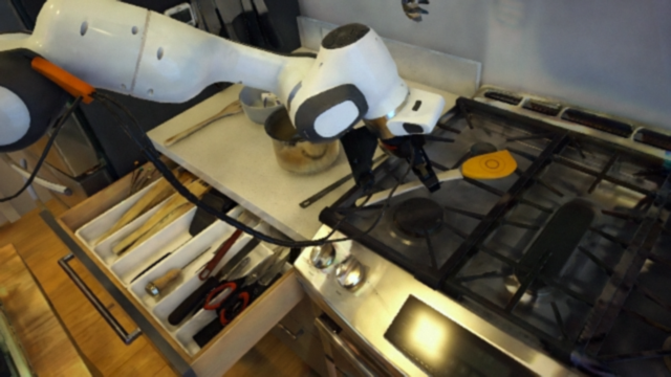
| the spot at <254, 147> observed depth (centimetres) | 118.6 |
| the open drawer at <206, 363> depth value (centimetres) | 85.9 |
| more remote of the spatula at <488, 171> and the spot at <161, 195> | spot at <161, 195> |
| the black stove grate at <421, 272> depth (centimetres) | 77.3 |
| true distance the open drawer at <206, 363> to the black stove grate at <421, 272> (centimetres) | 44.0 |
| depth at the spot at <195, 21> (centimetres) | 127.5 |
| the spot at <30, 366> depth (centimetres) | 78.8 |
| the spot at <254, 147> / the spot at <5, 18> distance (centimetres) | 59.4 |
